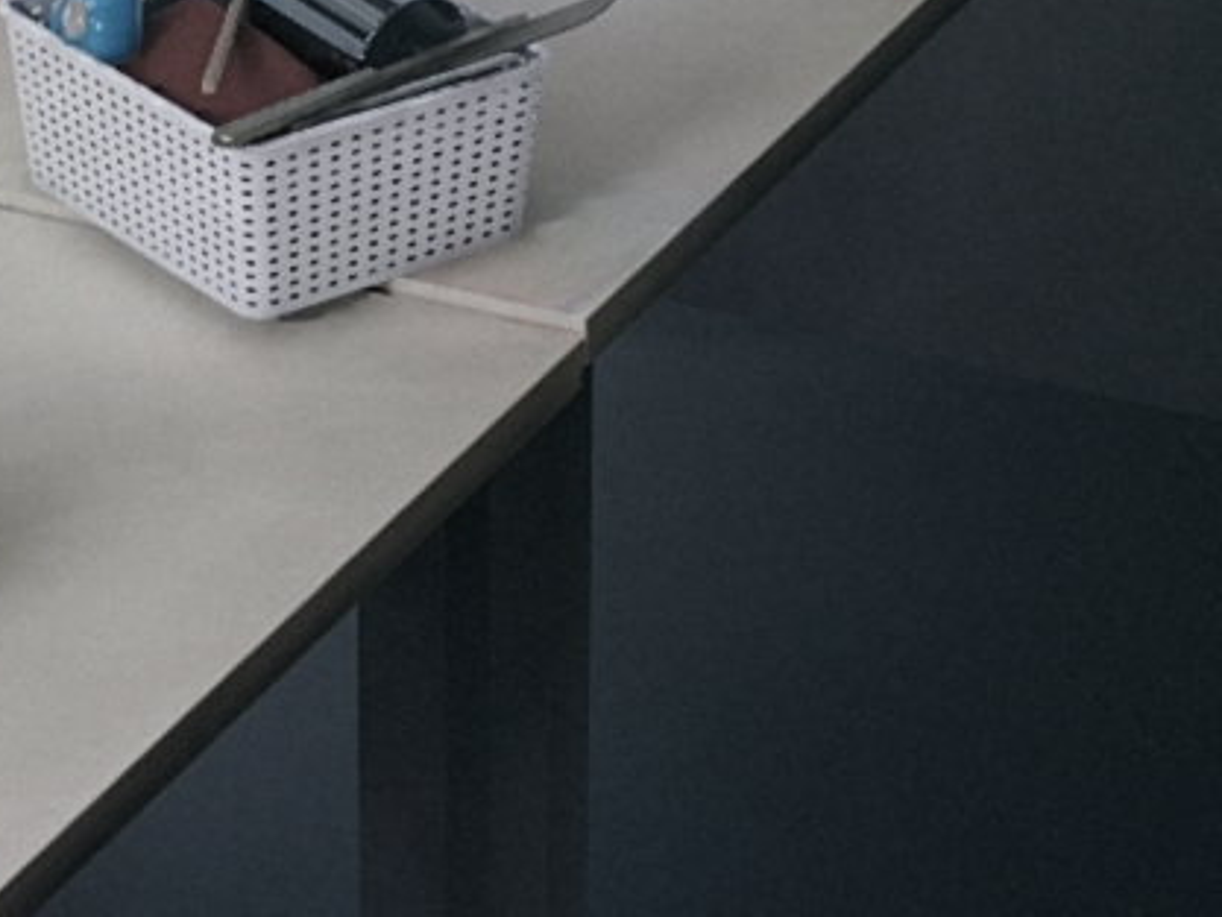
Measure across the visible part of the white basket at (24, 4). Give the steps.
Real size ≈ 23.5 cm
Opposite edges: (23, 131), (524, 198)
Size in pixels = sqrt((524 - 23)^2 + (198 - 131)^2) = 505 px
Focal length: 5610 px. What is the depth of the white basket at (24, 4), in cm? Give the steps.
Depth = focal length * real size / size in pixels = 5610 * 23.5 / 505 = 261.1 cm
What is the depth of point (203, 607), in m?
2.257
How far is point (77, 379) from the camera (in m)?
2.445
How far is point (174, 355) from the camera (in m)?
2.463
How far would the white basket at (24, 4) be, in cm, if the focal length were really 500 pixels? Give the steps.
Depth = focal length * real size / size in pixels = 500 * 23.5 / 505 = 23.3 cm
